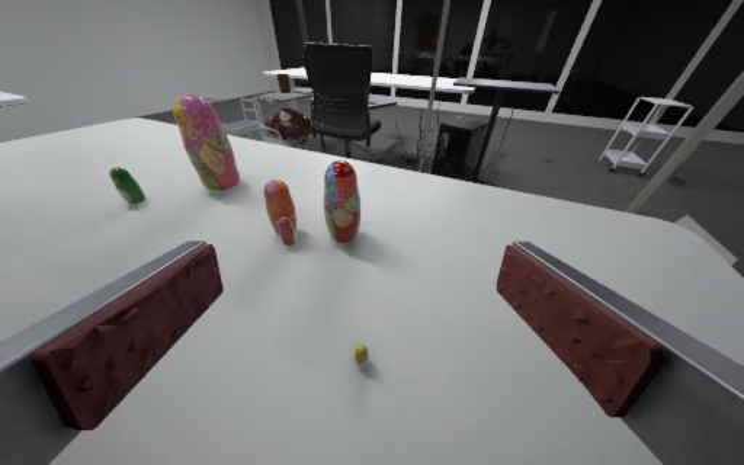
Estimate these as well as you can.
### Left/right offset of the orange doll at x=276, y=191 with respect to the end effector? Tell me briefly.
That's 12.4cm left.

### Gripper needs to face pixel x=195, y=404. What's the shift across and up/down? Tell me briefly.
It needs 14.9cm left and 17.8cm down.

### How much do the fingers need to go left or right to get in line with pixel x=471, y=227? Tell me briefly.
It's 19.0cm right.

### How far does the arm still need to advance before the fingertips are even with the orange doll at x=276, y=191? Tell me briefly.
27.7cm or so.

### Along the gripper's own up/down axis, how far is pixel x=627, y=292 from the gripper's pointing line? Tell me briefly.
Around 15.1cm down, I think.

